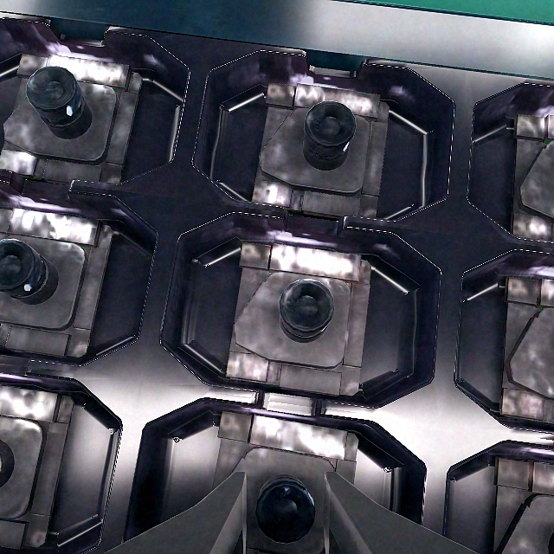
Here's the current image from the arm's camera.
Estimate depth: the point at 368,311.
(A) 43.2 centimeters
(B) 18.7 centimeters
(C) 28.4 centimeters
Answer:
B
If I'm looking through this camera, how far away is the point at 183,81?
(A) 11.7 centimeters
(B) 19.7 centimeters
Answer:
B
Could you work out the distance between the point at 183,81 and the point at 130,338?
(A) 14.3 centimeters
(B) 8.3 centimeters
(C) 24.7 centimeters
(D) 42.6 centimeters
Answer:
B
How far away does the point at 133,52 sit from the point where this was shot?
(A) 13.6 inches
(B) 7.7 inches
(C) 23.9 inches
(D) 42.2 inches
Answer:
B
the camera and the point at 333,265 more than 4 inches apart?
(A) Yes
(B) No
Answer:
A
